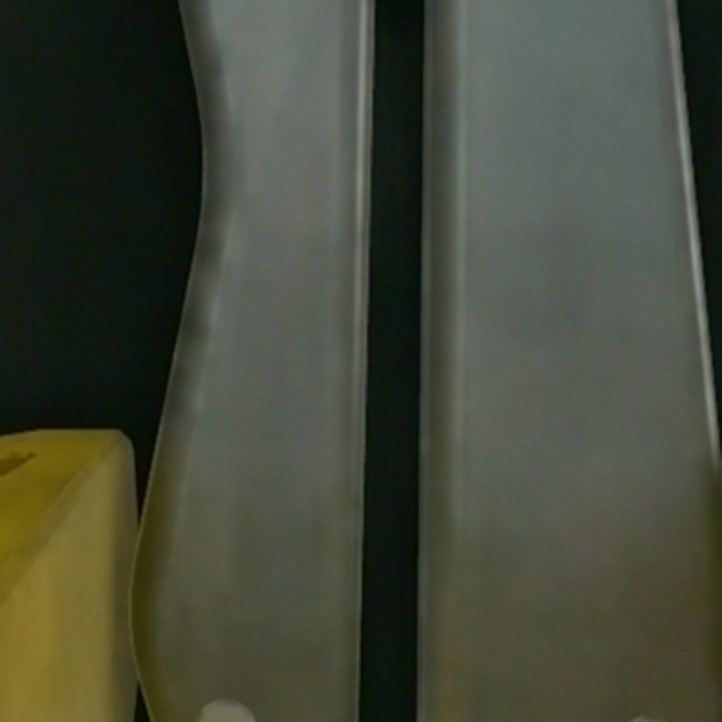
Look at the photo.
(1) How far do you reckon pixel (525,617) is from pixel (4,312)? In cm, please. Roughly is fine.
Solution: About 4 cm, straight-line.
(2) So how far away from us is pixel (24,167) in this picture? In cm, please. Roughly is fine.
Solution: Estimated at 10 cm.
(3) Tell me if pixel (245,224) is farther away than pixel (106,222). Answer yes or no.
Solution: No.
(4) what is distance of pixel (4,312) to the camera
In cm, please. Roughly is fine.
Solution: 10 cm from the camera.
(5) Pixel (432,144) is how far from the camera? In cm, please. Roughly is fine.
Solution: That's 8 cm.
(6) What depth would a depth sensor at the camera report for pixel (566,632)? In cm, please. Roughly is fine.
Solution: 8 cm, roughly.
